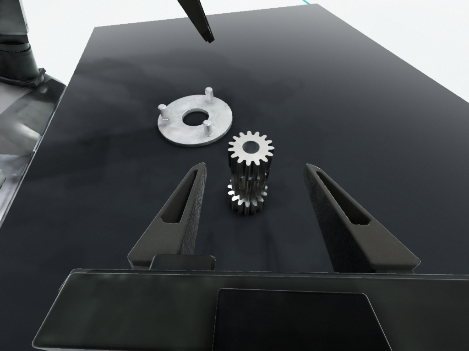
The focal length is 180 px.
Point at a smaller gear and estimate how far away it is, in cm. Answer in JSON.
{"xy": [242, 151], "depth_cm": 16.3}
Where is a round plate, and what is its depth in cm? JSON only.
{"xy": [182, 136], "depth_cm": 31.4}
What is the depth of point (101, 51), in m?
0.508
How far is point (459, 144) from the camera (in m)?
0.305
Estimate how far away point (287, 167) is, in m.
0.284
